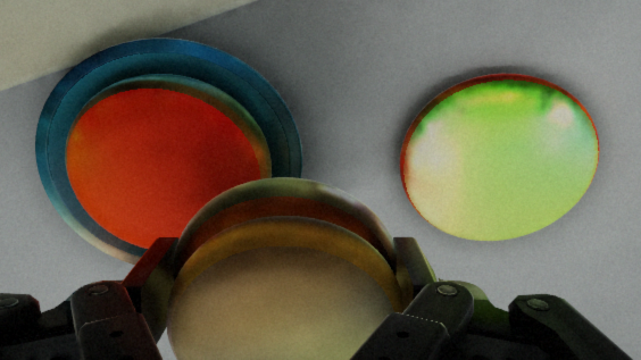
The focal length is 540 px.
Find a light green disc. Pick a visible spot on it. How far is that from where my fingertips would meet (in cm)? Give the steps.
Where the fingertips would meet: at (288, 259), depth ≈ 17.7 cm
Light green disc: at (517, 130), depth ≈ 20.0 cm
Forward = object depth - fingertip depth = 20.0 - 17.7 = 2.3 cm
Right of the fingertips ≈ 8.3 cm
Down from the fingertips ≈ -4.2 cm
Distance = √(forward² + right² + down²) = √(2.3² + 8.3² + (-4.2)²) = 9.6 cm
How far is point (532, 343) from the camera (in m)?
0.12
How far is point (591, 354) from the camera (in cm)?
10.0
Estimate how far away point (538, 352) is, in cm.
11.5
